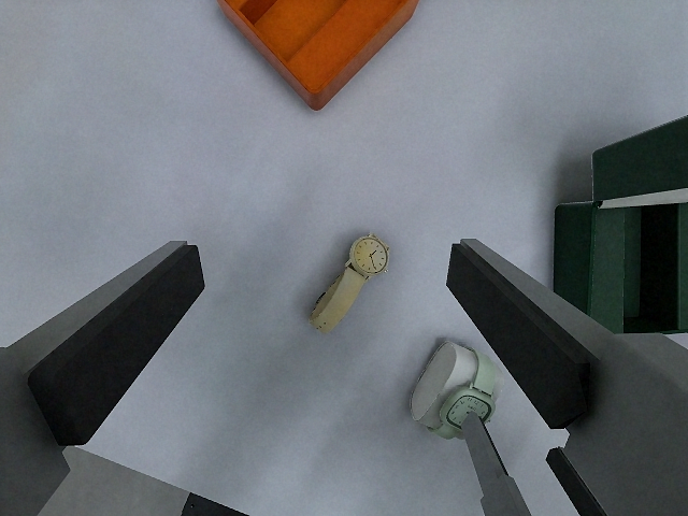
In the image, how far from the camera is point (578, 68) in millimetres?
254

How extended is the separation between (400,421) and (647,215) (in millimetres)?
272

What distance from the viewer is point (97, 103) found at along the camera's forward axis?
0.237 metres

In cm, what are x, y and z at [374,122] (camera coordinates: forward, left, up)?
(25.1, -2.4, 10.9)

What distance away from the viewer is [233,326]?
26.8 centimetres

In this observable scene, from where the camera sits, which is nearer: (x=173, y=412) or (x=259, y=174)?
(x=259, y=174)

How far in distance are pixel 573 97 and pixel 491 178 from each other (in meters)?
0.092

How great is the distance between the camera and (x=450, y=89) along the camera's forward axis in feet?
0.824

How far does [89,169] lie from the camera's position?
0.800 ft

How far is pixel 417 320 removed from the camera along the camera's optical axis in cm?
27.5

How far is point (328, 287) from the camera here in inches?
10.52

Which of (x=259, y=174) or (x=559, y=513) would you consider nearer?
(x=259, y=174)

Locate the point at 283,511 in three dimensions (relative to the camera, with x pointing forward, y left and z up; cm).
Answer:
(29.3, 5.7, -23.6)

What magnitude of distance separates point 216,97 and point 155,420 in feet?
0.908

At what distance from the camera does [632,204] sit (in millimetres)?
225

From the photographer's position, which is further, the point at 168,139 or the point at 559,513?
the point at 559,513
